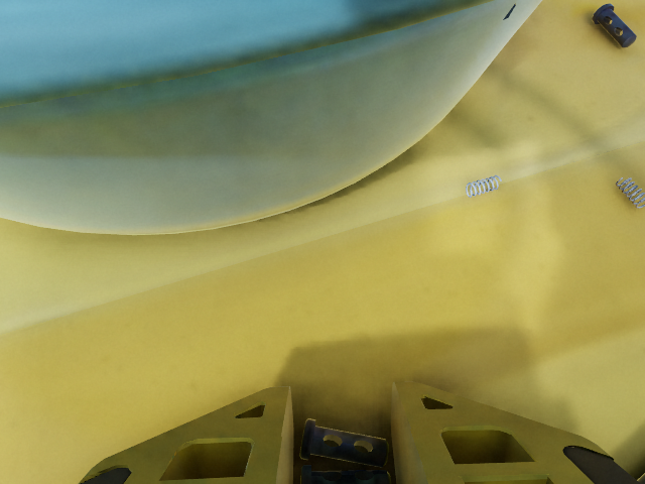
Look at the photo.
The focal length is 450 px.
Let me know the depth of the dark flanged cylinder at <606, 11>. No need to be exact. Answer: ~0.16m
How long would a straight line from the spot at pixel <549, 330> to the dark flanged cylinder at <606, 11> be? No need to be exact. Answer: ~0.12m
I want to know how far the dark plug at <350, 441> is from the camera. No need to be exact. Answer: ~0.09m
Which is nearer to us in this shot, the spot at pixel <568, 227> or the spot at pixel <298, 153>? Answer: the spot at pixel <298, 153>
